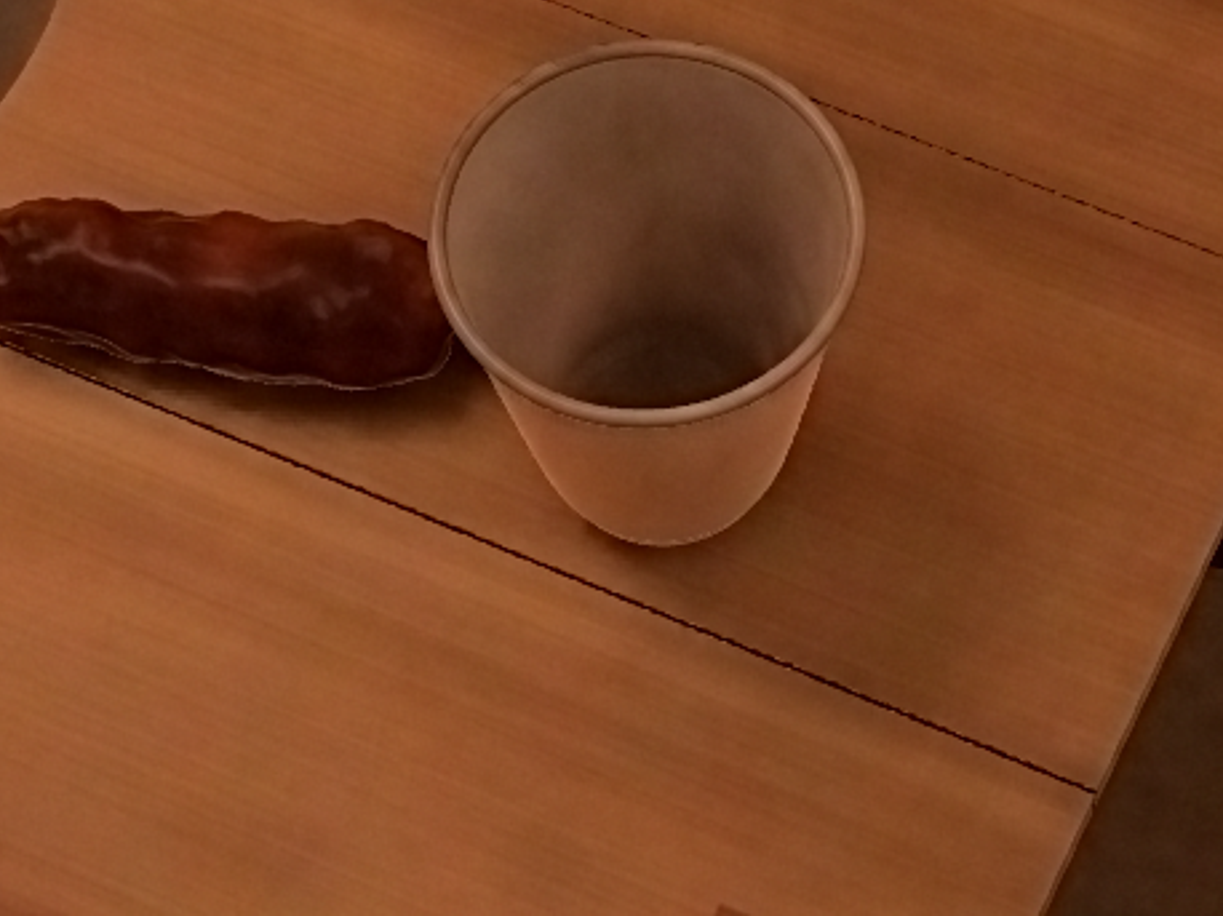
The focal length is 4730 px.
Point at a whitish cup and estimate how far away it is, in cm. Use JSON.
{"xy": [735, 241], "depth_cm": 121.1}
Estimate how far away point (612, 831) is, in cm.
119.0
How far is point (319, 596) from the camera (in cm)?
122.1
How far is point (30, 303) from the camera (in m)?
1.234
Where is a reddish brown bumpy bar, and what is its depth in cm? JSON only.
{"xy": [57, 287], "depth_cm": 123.3}
